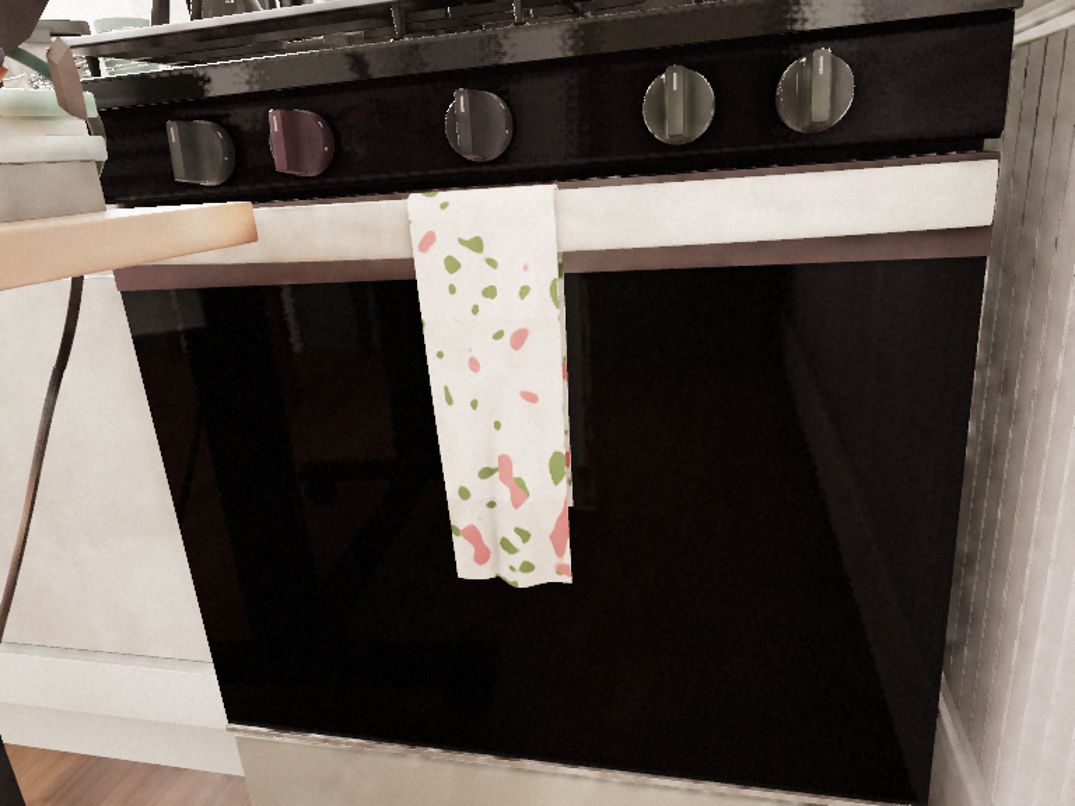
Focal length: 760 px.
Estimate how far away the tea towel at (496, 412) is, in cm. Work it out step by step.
Physical size ~ 32.4 cm
Edge pixels: (482, 189), (508, 583)
Size in pixels = sqrt((508 - 482)**2 + (583 - 189)**2) = 395 px
Distance = focal length * physical size / size in pixels = 760 * 32.4 / 395 = 62.3 cm
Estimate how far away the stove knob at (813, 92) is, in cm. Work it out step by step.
Physical size ~ 5.1 cm
Edge pixels: (788, 67), (840, 118)
Size in pixels = sqrt((840 - 788)**2 + (118 - 67)**2) = 73 px
Distance = focal length * physical size / size in pixels = 760 * 5.1 / 73 = 53.1 cm
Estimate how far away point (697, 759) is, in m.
0.754
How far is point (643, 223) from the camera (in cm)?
54.6
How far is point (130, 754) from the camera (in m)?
1.127
